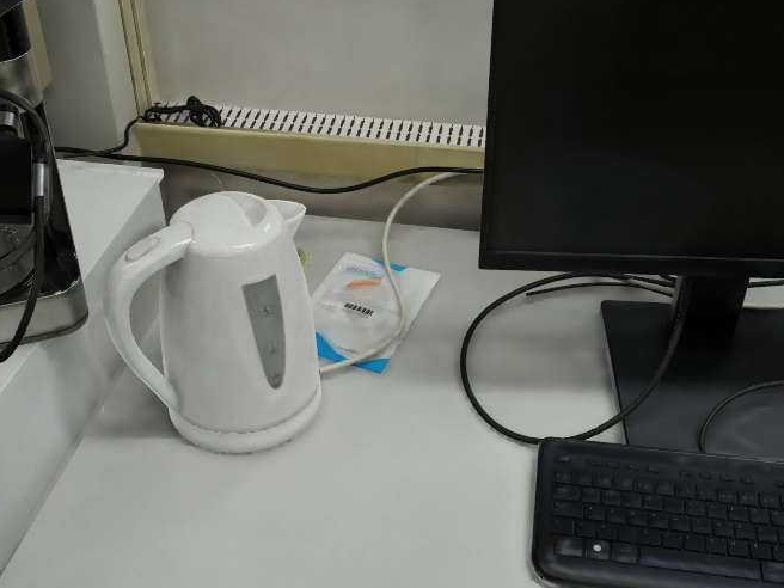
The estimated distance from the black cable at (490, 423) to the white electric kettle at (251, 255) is 12.4 inches.
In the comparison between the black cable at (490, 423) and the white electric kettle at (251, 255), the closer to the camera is the white electric kettle.
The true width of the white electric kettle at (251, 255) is 7.5 inches.
